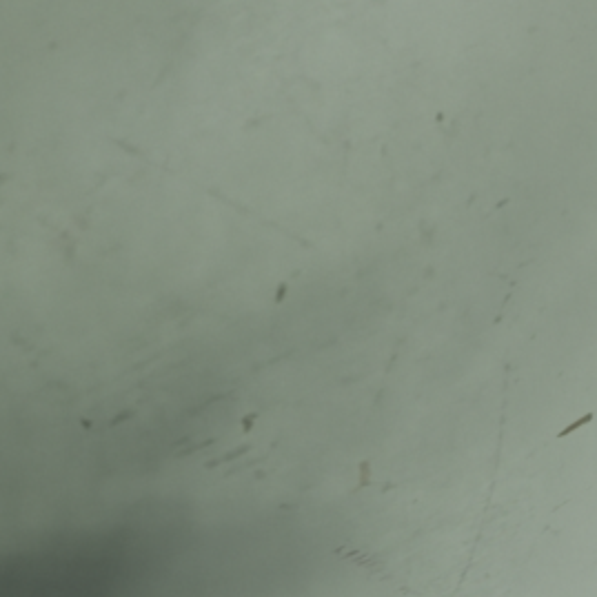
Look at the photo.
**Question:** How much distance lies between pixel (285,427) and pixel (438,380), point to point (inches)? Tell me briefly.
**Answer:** About 1.6 in.

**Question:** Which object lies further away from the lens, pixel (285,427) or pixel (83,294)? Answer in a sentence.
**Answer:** My answer is pixel (285,427).

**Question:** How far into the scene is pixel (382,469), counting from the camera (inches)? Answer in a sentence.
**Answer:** It's roughly 6.9 in from the lens.

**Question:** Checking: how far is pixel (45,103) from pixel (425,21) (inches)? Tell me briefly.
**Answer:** Looks like 3.2 in.

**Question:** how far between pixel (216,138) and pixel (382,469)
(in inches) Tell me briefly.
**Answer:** Roughly 3.8 in.

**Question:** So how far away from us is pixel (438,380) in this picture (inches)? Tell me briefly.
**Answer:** 6.6 in, roughly.

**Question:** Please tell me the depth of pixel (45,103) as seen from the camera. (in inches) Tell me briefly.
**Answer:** 4.7 in.

